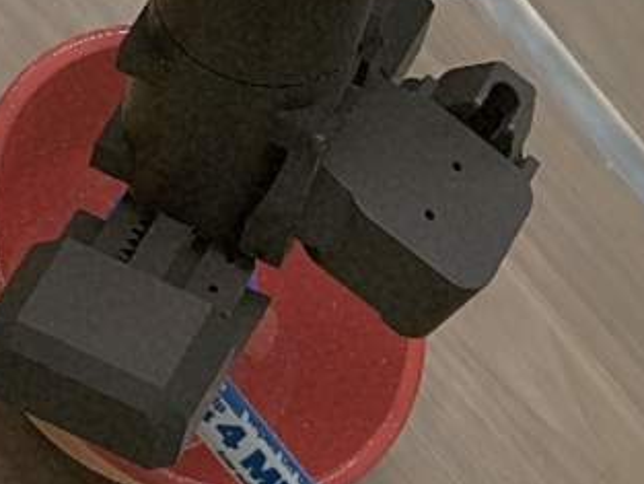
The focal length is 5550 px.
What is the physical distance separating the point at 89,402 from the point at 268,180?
8.0cm

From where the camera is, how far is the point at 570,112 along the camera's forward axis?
6.237 ft

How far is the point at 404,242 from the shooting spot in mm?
1486

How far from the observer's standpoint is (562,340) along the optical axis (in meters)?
1.855

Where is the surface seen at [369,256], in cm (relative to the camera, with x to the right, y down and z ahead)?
(1.3, 0.4, 149.4)

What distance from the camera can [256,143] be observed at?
4.859 feet

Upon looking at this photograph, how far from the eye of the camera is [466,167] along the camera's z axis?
4.952 feet

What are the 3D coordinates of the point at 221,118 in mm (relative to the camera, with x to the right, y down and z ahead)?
(-27, -33, 1474)

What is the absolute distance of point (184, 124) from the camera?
1.482m

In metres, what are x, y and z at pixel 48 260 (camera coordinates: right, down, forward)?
(-0.073, 0.005, 1.485)

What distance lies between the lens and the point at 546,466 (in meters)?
1.828

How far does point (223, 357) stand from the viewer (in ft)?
4.873

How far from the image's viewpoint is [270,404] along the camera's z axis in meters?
1.761
